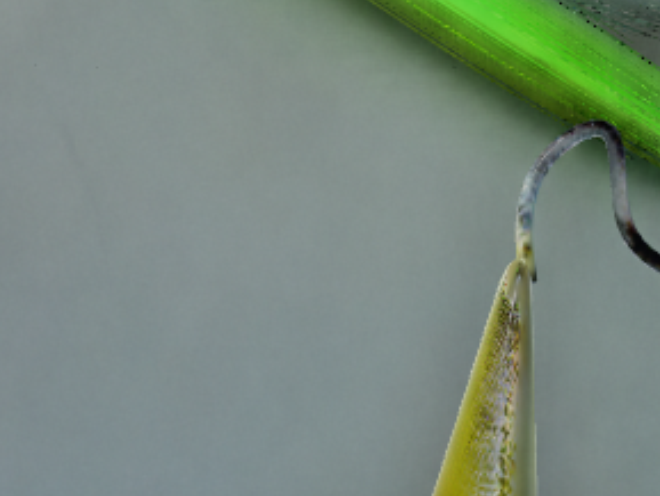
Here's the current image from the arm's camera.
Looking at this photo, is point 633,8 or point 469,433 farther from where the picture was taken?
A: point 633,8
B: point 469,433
A: point 633,8

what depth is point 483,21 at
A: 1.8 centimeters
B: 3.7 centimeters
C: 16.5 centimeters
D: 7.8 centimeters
C: 16.5 centimeters

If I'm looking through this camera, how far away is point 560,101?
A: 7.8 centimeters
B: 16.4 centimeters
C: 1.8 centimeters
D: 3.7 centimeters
B: 16.4 centimeters

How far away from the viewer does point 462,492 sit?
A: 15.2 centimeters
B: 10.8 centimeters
B: 10.8 centimeters

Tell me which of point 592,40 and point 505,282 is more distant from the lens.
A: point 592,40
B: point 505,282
A: point 592,40

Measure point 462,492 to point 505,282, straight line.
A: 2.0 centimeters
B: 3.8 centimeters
A: 2.0 centimeters

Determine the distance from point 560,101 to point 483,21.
1.4 centimeters

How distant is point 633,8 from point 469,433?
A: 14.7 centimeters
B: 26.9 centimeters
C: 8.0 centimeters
C: 8.0 centimeters

